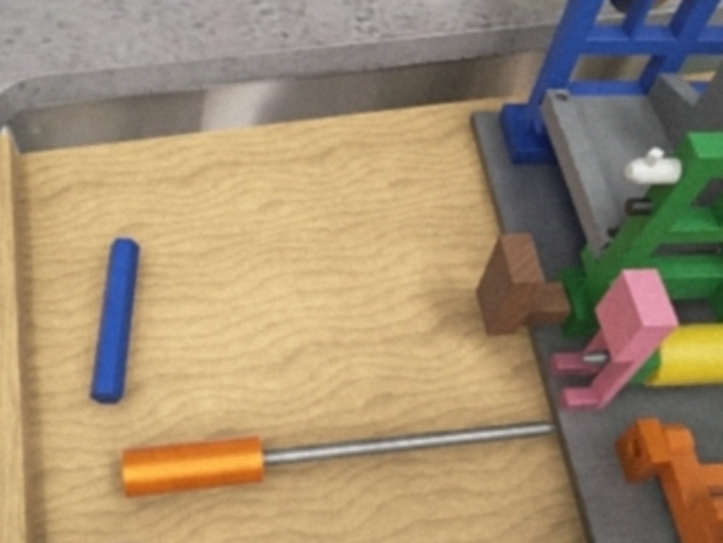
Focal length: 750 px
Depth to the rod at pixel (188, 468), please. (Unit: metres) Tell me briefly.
Looking through the camera, the rod at pixel (188, 468) is about 0.25 m away.

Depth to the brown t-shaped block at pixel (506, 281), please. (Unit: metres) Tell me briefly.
Looking through the camera, the brown t-shaped block at pixel (506, 281) is about 0.28 m away.

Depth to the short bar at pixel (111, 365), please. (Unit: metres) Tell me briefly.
Looking through the camera, the short bar at pixel (111, 365) is about 0.28 m away.

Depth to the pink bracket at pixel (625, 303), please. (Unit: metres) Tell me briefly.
Looking through the camera, the pink bracket at pixel (625, 303) is about 0.25 m away.

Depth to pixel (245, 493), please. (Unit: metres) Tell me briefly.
Looking through the camera, pixel (245, 493) is about 0.27 m away.

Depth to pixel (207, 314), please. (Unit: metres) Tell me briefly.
Looking through the camera, pixel (207, 314) is about 0.31 m away.

